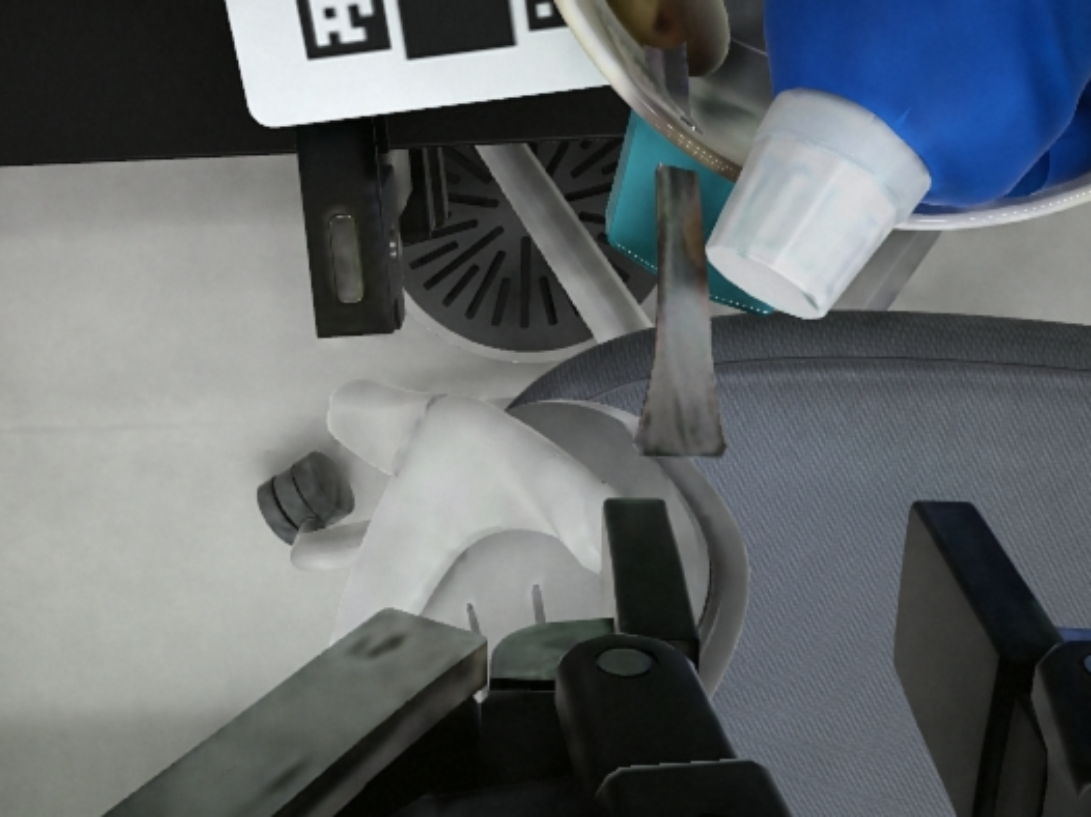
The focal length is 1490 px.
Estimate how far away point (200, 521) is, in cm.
124.7
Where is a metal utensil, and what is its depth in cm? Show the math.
Pixel: (681, 312)
Edge pixels: (680, 168), (680, 458)
Apparent size = 458 − 168 = 290 px
Actual size ≈ 4.3 cm
Distance = focal length × actual size / apparent size = 1490 × 4.3 / 290 = 22.1 cm
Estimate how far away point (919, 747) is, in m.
0.67
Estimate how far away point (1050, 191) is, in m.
0.22
